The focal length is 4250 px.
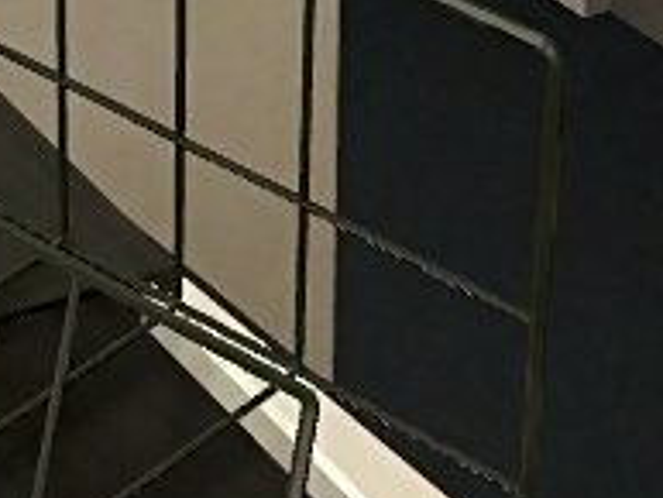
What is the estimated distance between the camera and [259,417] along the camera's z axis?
93.4cm

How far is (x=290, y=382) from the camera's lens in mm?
846

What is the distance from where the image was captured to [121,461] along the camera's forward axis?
911 mm

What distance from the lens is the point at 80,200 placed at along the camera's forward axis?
998 mm

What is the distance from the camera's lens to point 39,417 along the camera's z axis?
0.925 m

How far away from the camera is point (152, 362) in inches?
37.16

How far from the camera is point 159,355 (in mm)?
946
